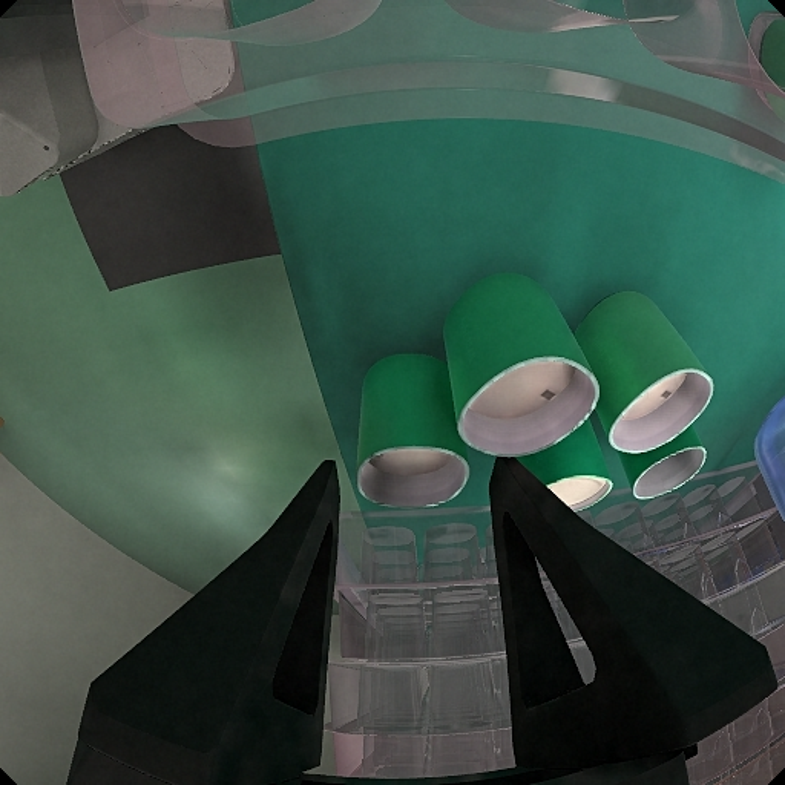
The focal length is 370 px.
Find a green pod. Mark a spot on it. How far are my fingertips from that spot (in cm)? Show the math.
Where the fingertips would meet: pixel (415, 474), depth ≈ 9.6 cm
Green pod: pixel (500, 327), depth ≈ 7.1 cm
Forward = object depth - fingertip depth = 7.1 - 9.6 = -2.5 cm
Right of the fingertips ≈ 1.5 cm
Down from the fingertips ≈ -3.4 cm
Straight-line distance = √(forward² + right² + down²) = √((-2.5)² + 1.5² + (-3.4)²) = 4.5 cm
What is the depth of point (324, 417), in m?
1.297
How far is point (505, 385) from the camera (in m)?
0.082
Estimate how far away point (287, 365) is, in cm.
111.9
